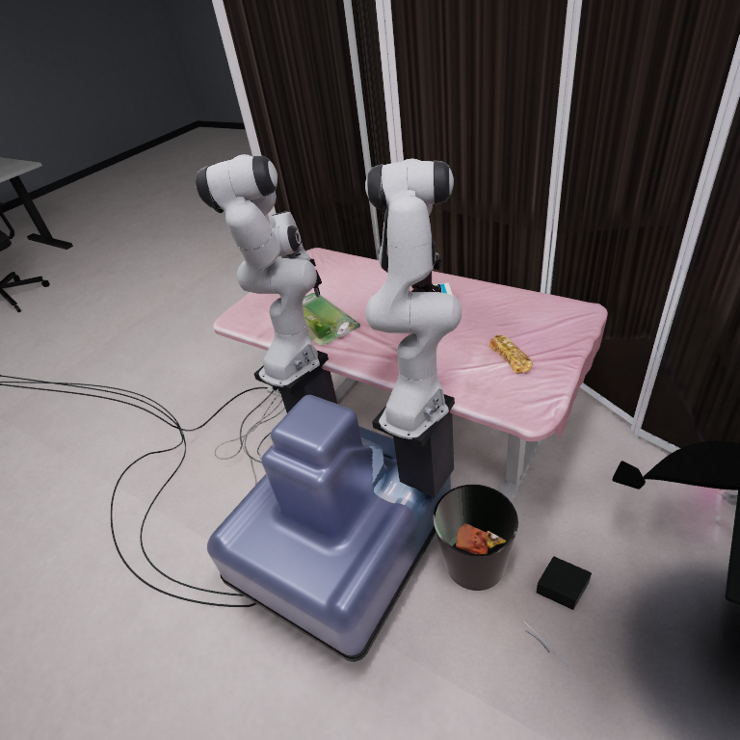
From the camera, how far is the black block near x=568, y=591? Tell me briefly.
The black block near x=568, y=591 sits 5.9 ft from the camera.
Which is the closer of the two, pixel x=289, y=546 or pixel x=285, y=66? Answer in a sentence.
In this photo, of pixel x=289, y=546 and pixel x=285, y=66, the one closer to the camera is pixel x=289, y=546.
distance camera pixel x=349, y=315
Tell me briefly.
The z-distance from the camera to pixel x=349, y=315 is 6.8 ft.
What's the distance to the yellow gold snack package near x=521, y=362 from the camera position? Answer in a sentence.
The distance between the camera and the yellow gold snack package near x=521, y=362 comes out to 5.6 ft.
